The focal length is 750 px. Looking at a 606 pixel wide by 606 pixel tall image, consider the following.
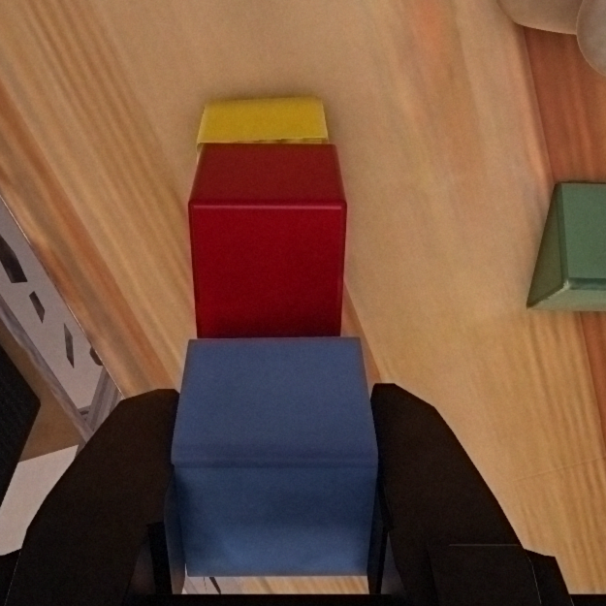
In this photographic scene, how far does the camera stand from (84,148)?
0.190 meters

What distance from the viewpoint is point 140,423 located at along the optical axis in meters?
0.117

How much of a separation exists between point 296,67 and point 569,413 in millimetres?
142

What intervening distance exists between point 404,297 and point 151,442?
0.396 ft

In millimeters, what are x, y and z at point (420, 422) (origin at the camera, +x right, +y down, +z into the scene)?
(19, 19, 120)

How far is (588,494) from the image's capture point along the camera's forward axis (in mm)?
265

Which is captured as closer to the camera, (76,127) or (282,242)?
(282,242)

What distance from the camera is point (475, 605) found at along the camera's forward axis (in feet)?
0.292

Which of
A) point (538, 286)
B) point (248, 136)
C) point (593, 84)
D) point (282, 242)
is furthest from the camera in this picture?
point (538, 286)

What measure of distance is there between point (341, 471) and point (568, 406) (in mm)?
157

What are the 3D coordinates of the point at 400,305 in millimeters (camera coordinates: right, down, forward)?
(29, 1, 220)

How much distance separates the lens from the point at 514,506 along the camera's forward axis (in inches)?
10.53

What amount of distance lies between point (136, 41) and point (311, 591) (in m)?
0.211

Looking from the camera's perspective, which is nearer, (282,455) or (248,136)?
(282,455)

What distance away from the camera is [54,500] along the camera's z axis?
0.099 meters

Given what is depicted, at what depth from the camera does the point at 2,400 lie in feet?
2.096

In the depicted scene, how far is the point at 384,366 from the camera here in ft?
0.761
